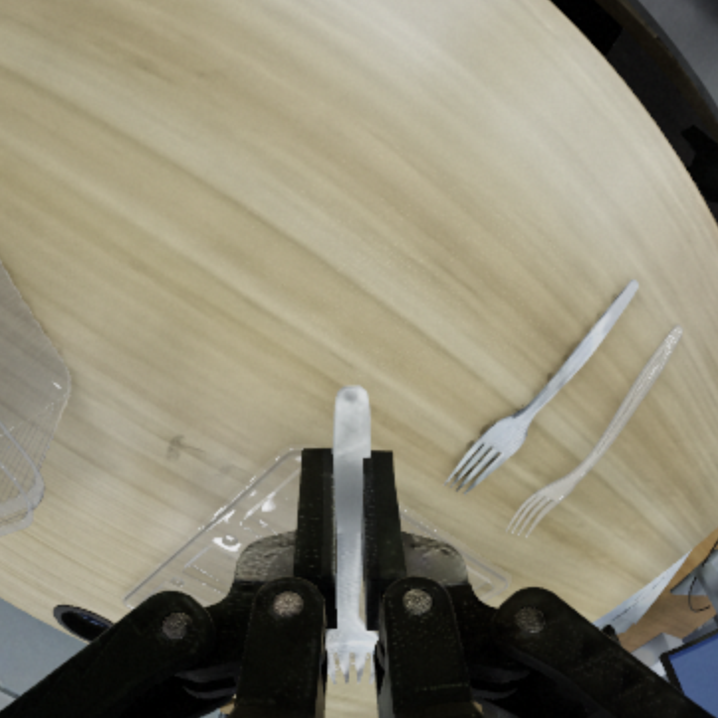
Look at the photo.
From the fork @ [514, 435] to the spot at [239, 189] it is 19.5 centimeters.
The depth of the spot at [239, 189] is 17.6 centimeters.
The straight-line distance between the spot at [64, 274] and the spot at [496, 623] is 22.9 centimeters.
